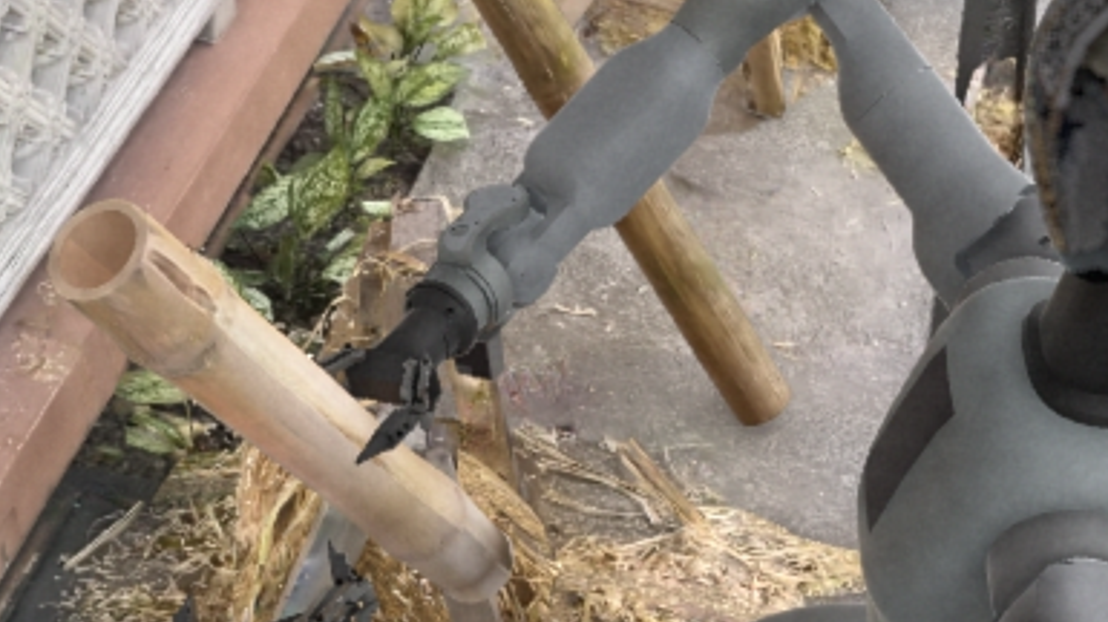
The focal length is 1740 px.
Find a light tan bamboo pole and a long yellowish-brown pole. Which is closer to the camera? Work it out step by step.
Light tan bamboo pole: pixel (174, 312), depth ≈ 113.2 cm
Long yellowish-brown pole: pixel (556, 82), depth ≈ 205.6 cm
Compare the depths: 113.2 < 205.6
Answer: light tan bamboo pole
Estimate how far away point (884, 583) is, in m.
1.39
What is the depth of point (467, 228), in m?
1.49
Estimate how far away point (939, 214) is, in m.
1.49
